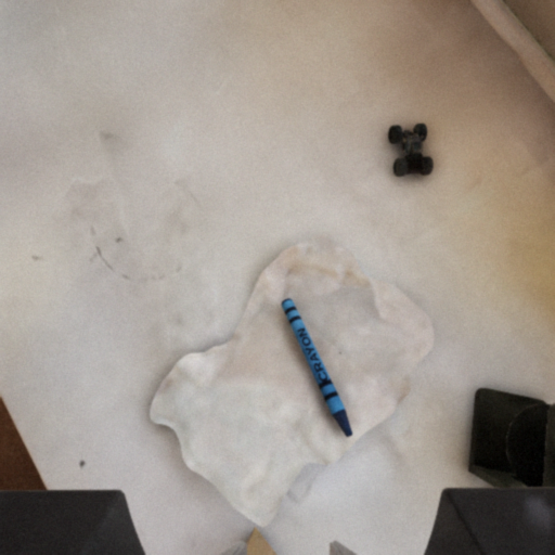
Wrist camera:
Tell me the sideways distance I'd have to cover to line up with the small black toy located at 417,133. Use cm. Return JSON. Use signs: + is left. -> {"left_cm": -9.4}
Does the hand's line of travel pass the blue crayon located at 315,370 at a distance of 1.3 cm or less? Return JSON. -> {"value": false}
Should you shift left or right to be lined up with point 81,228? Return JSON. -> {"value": "left"}
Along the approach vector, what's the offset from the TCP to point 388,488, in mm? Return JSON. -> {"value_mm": 94}
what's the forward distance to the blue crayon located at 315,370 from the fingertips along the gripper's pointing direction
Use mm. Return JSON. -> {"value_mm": 85}
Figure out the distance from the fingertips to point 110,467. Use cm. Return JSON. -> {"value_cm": 15.0}
